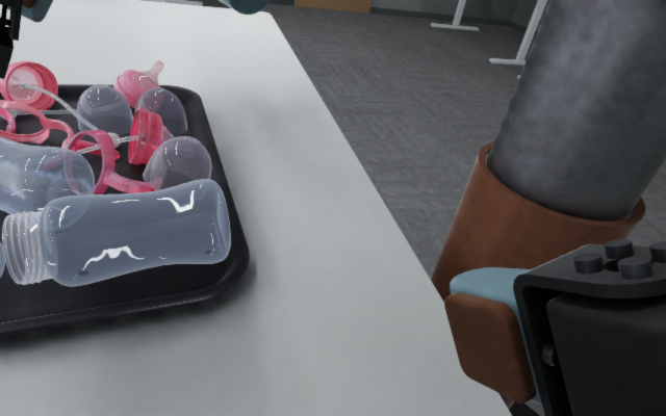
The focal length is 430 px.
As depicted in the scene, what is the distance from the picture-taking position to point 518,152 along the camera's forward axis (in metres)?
0.378

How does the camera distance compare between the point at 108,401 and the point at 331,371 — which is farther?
the point at 331,371

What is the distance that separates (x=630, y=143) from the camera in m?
0.326

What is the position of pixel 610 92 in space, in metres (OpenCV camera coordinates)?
(0.202, -0.084, 0.313)

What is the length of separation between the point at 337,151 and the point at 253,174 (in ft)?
0.416

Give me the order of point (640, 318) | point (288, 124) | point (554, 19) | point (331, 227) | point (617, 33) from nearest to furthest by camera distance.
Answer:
point (640, 318)
point (617, 33)
point (554, 19)
point (331, 227)
point (288, 124)

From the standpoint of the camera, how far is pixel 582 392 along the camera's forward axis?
6.7 cm

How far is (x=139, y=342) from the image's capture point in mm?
295

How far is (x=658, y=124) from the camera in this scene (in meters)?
0.318

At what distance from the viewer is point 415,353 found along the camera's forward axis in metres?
0.320

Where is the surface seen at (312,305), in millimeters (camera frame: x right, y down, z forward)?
(-16, 78, 344)

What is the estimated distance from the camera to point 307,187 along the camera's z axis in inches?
18.98

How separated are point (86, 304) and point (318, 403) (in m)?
0.181

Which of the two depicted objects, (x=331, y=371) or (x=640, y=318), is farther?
(x=331, y=371)

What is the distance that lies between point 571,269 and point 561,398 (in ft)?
0.084

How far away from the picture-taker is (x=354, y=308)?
0.347 metres

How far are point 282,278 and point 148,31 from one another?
731 mm

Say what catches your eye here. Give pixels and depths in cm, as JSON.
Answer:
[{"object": "pink bottle handle", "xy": [51, 123], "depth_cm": 45.2}, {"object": "clear plastic baby bottle", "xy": [190, 228], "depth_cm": 31.5}]
